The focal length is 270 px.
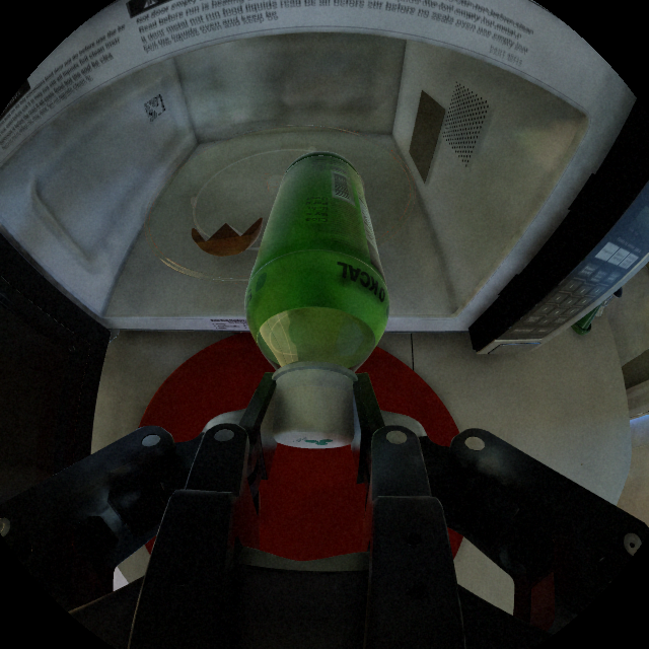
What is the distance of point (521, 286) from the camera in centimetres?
16.9

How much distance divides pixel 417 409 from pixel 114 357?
37.9 centimetres

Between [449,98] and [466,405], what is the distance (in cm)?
33.8

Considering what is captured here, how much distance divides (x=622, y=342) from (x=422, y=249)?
0.791m

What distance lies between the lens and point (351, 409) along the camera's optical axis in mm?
84

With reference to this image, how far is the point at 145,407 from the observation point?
250mm

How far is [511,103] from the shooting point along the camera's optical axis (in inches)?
4.29

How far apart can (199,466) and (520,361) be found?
361mm

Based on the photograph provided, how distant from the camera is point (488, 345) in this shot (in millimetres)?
226

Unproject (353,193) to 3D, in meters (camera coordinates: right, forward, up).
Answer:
(0.017, 0.140, 0.076)

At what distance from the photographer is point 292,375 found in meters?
0.086

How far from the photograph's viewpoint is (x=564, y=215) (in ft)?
0.364

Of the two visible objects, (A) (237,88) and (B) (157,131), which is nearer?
(B) (157,131)

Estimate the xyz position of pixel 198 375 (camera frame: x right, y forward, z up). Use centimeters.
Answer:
(-13.9, 26.6, -5.6)

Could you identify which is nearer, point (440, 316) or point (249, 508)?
point (249, 508)

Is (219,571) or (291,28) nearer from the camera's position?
(219,571)

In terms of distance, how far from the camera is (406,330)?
265 mm
